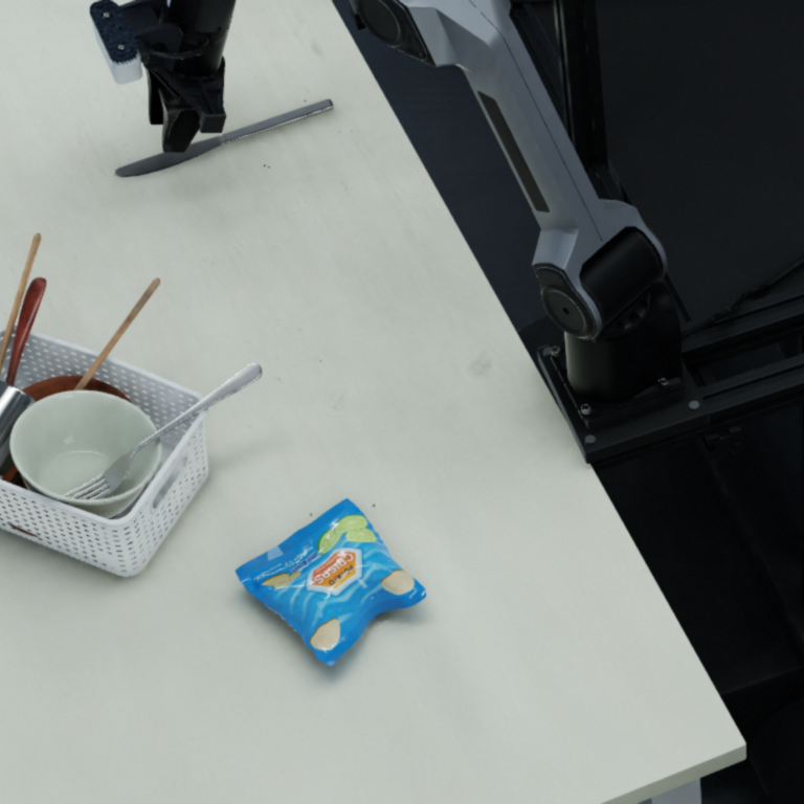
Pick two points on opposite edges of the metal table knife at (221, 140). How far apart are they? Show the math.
Actual size ~ 21.0 cm
Opposite edges: (118, 175), (332, 104)
Size in pixels = sqrt((332 - 118)**2 + (175 - 104)**2) = 225 px
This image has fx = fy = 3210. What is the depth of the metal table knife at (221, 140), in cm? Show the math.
Depth = focal length * actual size / size in pixels = 3210 * 21.0 / 225 = 299.6 cm
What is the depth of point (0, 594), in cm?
268.3
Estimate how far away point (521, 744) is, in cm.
255.4
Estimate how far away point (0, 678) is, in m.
2.630
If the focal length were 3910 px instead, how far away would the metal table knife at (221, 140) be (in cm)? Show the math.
Depth = focal length * actual size / size in pixels = 3910 * 21.0 / 225 = 364.9 cm
